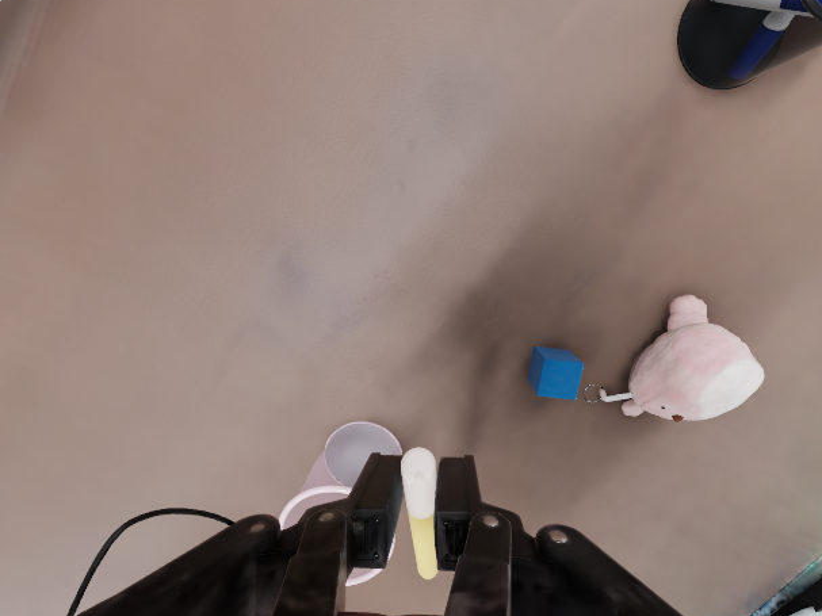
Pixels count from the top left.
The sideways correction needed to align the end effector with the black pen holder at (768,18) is 20.6 centimetres right.
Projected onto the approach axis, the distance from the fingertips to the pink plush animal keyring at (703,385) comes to 11.1 centimetres.
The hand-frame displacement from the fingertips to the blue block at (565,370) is 11.3 centimetres right, 2.8 centimetres up and 13.8 centimetres forward.
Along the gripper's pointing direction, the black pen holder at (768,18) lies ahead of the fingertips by 4.9 centimetres.
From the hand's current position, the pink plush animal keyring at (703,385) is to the right.
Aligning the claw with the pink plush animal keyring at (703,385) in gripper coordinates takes 20.8 centimetres right and 2.1 centimetres up.
